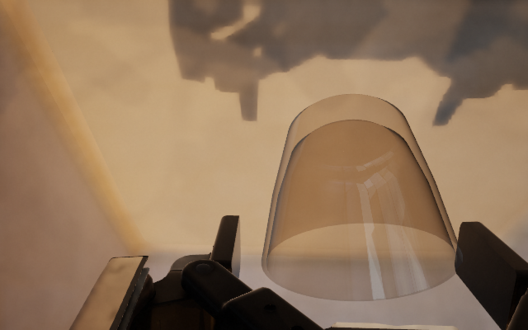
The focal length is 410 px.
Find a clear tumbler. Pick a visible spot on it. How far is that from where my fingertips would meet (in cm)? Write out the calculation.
Where the fingertips would meet: pixel (343, 226), depth ≈ 17.1 cm
Clear tumbler: pixel (322, 213), depth ≈ 14.0 cm
Ahead = object depth - fingertip depth = 14.0 - 17.1 = -3.1 cm
Right of the fingertips ≈ -1.3 cm
Down from the fingertips ≈ -0.9 cm
Distance = sqrt(ahead^2 + right^2 + down^2) = sqrt((-3.1)^2 + (-1.3)^2 + (-0.9)^2) = 3.5 cm
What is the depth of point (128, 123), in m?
0.21
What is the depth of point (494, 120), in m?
0.20
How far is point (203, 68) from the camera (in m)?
0.18
